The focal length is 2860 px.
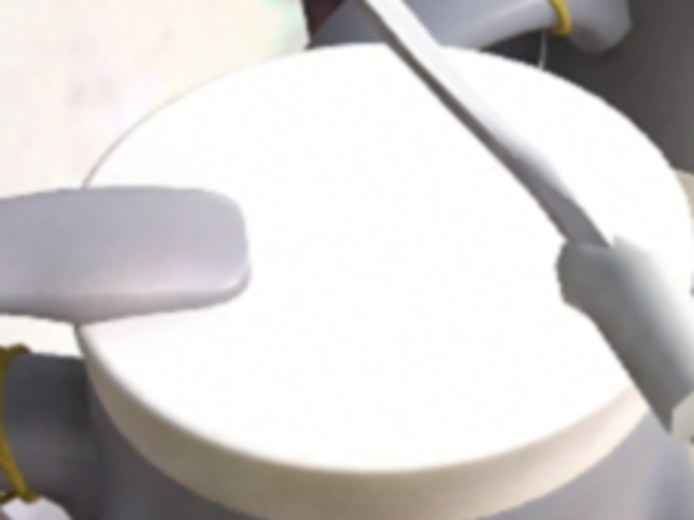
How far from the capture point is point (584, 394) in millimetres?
381

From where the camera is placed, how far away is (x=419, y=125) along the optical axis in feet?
1.39

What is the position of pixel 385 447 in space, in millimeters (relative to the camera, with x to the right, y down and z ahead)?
(5, 25, 375)

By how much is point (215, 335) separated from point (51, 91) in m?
0.43

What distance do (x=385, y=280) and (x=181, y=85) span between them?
419 mm

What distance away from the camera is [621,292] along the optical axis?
16.1 cm

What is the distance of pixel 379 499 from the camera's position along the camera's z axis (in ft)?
1.24

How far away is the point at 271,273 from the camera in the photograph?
15.78 inches

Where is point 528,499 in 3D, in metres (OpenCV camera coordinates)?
(0.024, 0.032, 0.388)

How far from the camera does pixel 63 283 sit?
0.39m

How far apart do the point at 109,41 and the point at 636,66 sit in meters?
0.35

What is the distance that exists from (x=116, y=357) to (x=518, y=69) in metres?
0.08

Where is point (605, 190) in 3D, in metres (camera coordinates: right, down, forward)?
(0.037, -0.010, 0.411)

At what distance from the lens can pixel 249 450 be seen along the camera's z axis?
376mm

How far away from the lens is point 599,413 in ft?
1.25

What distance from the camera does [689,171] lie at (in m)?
0.51
